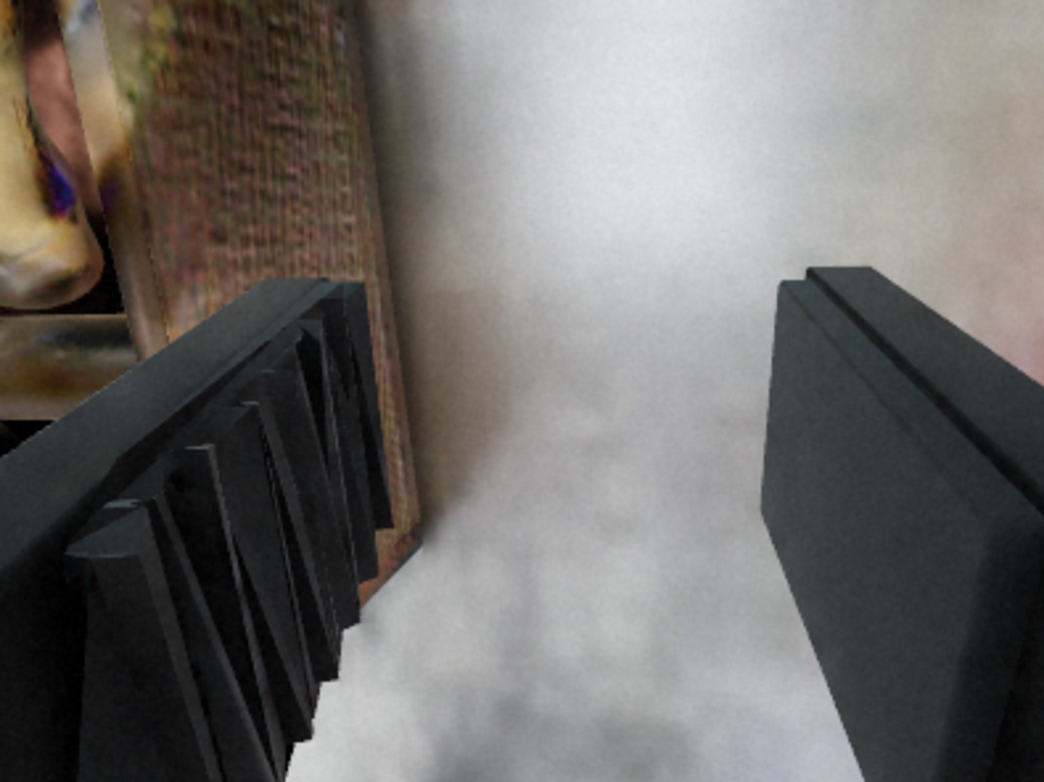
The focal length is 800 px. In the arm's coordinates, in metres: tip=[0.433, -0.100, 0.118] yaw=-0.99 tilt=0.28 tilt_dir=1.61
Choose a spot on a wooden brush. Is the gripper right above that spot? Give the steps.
Wooden brush: at (9, 262)
Going straight down, the gripper lands at: (711, 254)
Error right in the picture ≈ -0.172 m
Error up in the picture ≈ 0.004 m
Picture right, in the arm's axes = (cos(yaw), sin(yaw)) = (cos(-0.99), sin(-0.99)) = (0.549, -0.836)
Picture up, in the arm's axes = (-sin(yaw), cos(yaw)) = (0.836, 0.549)
Move = error right × picture right + error up × picture up = -0.172 × (0.549, -0.836) + 0.004 × (0.836, 0.549) = (-0.091, 0.146) m
New position = tip + move = (0.433, -0.100) + (-0.091, 0.146) = (0.342, 0.046) m
Length of the move = √((-0.091)² + 0.146²) = 0.172 m
Lined up (within 0.02 m)? 0.172 ≥ 0.02, so no
